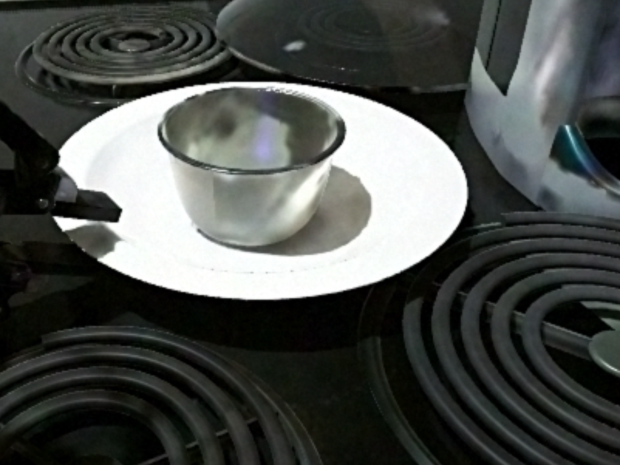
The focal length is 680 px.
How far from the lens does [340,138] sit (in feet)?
1.190

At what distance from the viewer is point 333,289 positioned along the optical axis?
0.305 meters

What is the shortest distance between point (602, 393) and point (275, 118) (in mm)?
225

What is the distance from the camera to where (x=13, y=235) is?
380mm

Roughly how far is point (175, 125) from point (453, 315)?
183 millimetres

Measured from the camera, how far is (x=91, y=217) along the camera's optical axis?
0.307 m

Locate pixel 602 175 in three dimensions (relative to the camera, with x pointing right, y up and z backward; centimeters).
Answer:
(15.7, 3.1, -40.3)

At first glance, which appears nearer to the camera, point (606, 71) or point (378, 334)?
point (378, 334)

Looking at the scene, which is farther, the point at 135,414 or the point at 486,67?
the point at 486,67

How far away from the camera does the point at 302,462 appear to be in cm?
27.1

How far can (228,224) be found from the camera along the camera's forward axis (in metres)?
0.359

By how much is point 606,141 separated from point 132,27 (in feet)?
1.355

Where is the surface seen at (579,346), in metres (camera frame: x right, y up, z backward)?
(0.120, -0.052, -0.335)

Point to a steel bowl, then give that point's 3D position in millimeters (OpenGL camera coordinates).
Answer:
(257, 139), at (-34, 58, -425)

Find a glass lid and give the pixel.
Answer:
(299,25)

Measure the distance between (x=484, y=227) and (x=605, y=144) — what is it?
0.392 ft

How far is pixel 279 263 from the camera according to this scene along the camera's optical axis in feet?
1.206

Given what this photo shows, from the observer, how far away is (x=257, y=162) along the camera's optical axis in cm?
43.0
